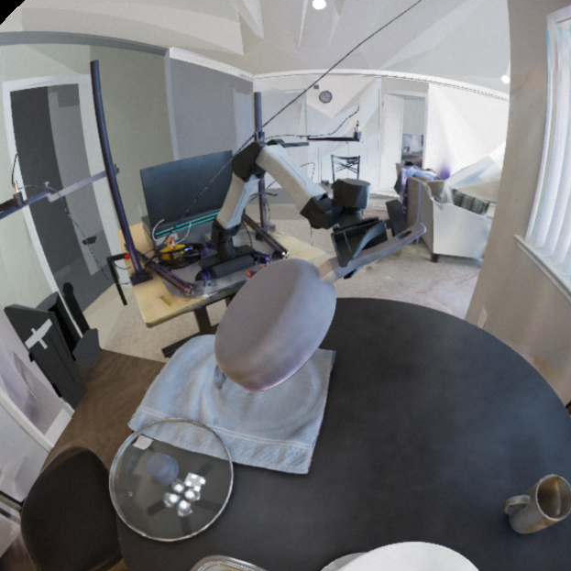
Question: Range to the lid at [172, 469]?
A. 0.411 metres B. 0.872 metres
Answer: A.

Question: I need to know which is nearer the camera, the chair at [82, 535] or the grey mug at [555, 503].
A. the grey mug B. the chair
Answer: A.

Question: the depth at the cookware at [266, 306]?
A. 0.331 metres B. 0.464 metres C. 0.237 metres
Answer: B.

